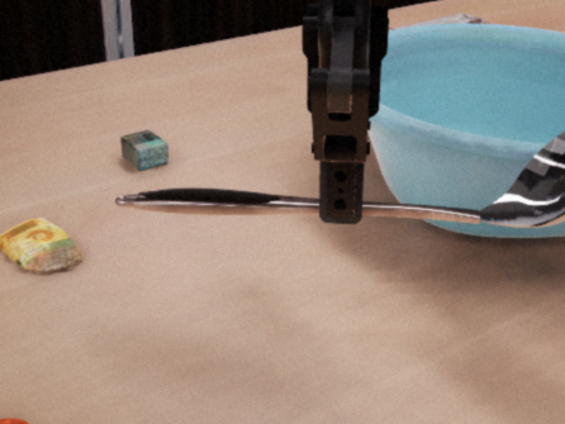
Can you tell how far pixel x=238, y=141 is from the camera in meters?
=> approximately 0.651 m
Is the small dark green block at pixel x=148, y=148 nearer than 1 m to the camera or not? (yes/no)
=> yes
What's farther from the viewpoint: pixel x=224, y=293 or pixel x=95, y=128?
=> pixel x=95, y=128
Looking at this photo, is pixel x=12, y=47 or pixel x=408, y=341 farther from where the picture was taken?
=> pixel x=12, y=47
